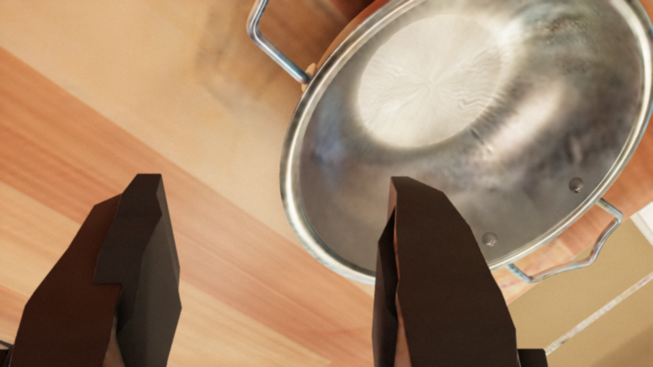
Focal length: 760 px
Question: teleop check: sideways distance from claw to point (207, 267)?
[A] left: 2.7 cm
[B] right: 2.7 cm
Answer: [A] left: 2.7 cm

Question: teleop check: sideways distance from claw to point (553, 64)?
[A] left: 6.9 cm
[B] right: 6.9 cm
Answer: [B] right: 6.9 cm

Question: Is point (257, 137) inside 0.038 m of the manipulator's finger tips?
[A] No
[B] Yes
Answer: [A] No

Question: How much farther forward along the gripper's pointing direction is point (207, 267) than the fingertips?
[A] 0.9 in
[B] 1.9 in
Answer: [B] 1.9 in

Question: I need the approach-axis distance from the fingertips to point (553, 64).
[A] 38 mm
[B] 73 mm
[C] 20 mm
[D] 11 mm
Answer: [B] 73 mm

